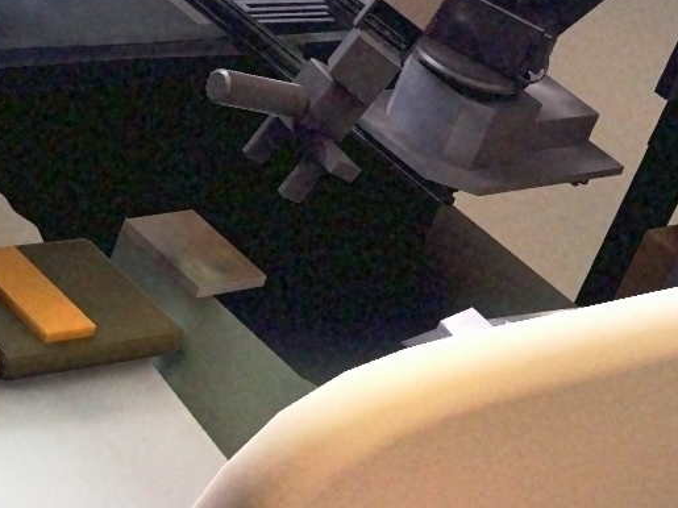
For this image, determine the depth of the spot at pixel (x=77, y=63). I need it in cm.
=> The spot at pixel (x=77, y=63) lies at roughly 181 cm from the camera.
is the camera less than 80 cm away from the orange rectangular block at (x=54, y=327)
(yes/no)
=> No
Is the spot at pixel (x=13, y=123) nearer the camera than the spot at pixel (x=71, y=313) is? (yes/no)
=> No
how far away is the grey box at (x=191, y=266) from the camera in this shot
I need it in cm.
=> From the viewpoint of this photo, the grey box at (x=191, y=266) is 202 cm away.
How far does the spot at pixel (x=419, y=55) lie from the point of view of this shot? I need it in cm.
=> The spot at pixel (x=419, y=55) appears at a camera distance of 180 cm.
